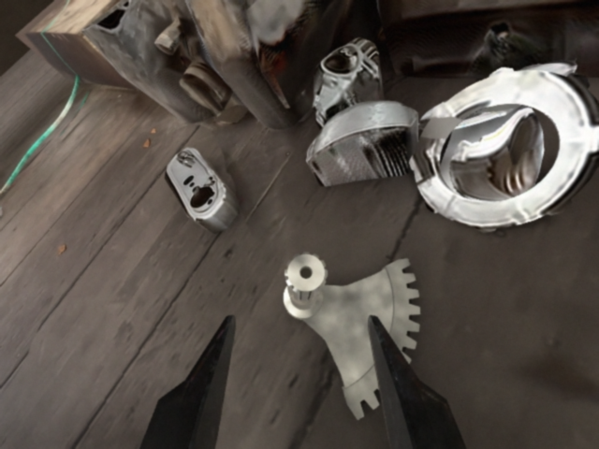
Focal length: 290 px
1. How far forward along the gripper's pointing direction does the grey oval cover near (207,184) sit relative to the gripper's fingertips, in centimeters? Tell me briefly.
Roughly 20.7 cm ahead of the tips.
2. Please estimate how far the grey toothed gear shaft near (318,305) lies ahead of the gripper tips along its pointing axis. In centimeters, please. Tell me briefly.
About 6.0 cm along the axis.
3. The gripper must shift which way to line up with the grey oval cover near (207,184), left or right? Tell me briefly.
Left.
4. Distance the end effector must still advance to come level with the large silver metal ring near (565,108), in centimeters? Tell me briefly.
The large silver metal ring near (565,108) is 9.4 cm ahead.
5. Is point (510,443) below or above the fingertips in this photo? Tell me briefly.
In the photo, point (510,443) is below the fingertips.
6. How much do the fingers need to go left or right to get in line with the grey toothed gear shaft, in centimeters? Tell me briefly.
Roughly 1.2 cm to the right.
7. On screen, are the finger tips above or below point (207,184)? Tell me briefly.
The finger tips appear below point (207,184) in the image.
